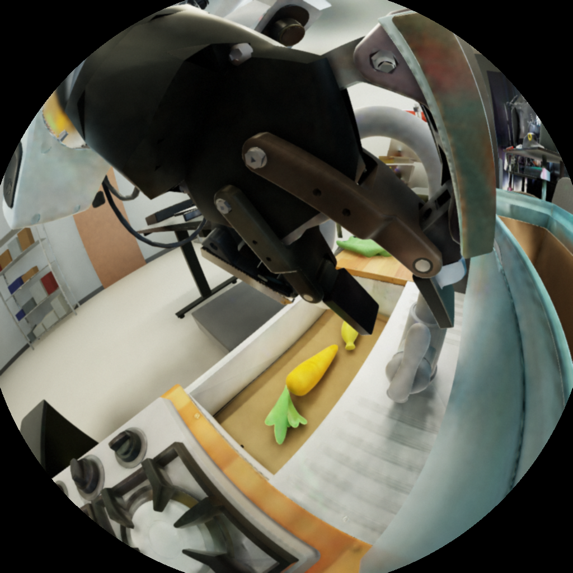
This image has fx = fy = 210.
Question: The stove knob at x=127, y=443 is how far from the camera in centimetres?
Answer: 11.8 cm

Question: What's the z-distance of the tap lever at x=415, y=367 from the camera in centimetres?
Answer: 10.2 cm

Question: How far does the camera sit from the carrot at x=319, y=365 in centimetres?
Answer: 27.7 cm

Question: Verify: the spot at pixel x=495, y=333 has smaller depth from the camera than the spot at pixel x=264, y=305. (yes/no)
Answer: Yes

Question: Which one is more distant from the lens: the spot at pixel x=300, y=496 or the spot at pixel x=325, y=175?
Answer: The spot at pixel x=300, y=496

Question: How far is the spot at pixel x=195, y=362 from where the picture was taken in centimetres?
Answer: 100.7 cm

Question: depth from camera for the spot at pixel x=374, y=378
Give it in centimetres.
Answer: 17.8 cm

